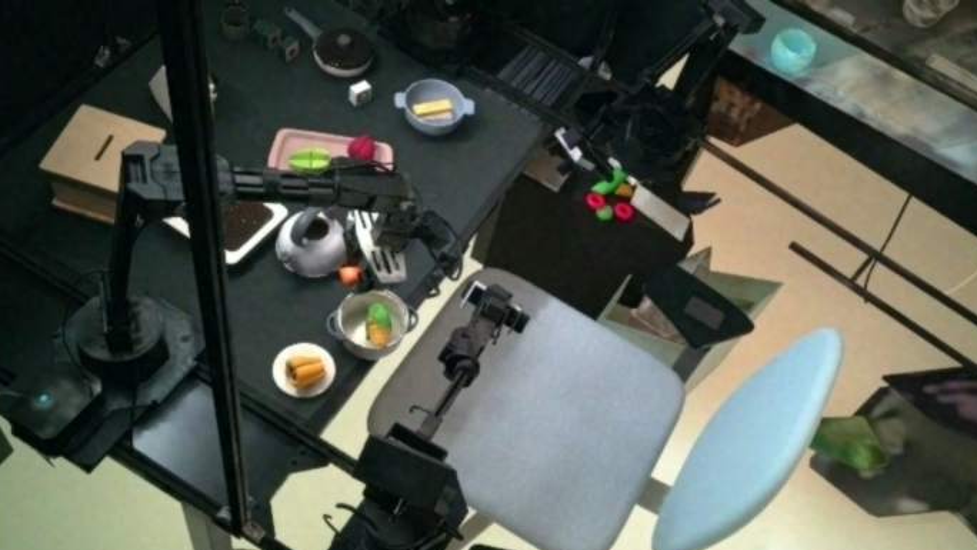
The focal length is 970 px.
Question: Would the dark brown lid make it through a 0.21 metres-wide passage? Reply YES or NO.
Answer: YES.

Question: What would you say the width of the teal container is?
Answer: Around 0.09 metres.

